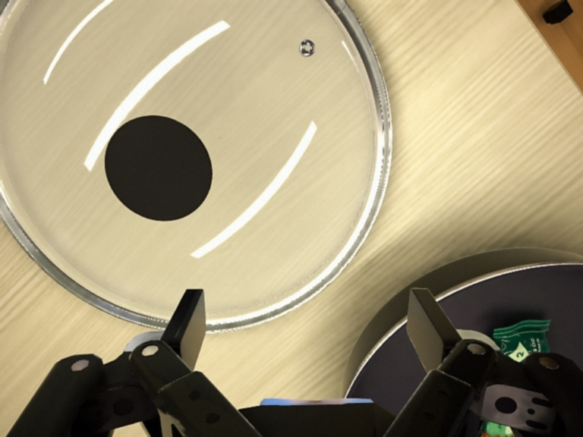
Taking depth into account, pixel 203,363 and pixel 516,406 are 10.5 inches apart.
Pixel 143,183 sits 8.3 inches from the camera.
The range from the camera to pixel 516,406 is 4.5 inches.
The photo places pixel 486,279 at a depth of 9.3 inches.
In the real scene, pixel 524,92 and pixel 143,183 are separated by 9.8 inches, point to point.
The nearer to the camera, of pixel 203,363 and pixel 173,381, is pixel 173,381.
Relative to the camera, pixel 524,92 sits at a depth of 10.2 inches.
The estimated depth of pixel 547,132 from the camera is 10.6 inches.
